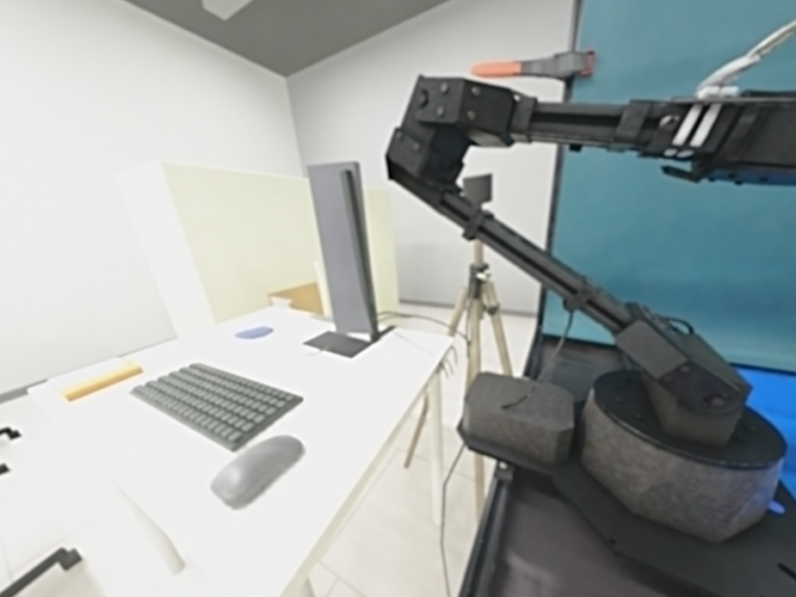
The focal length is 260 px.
width of the mouse at column 268, row 460 - 5.1 centimetres.
the keyboard at column 253, row 403 z-depth - 46.9 centimetres.
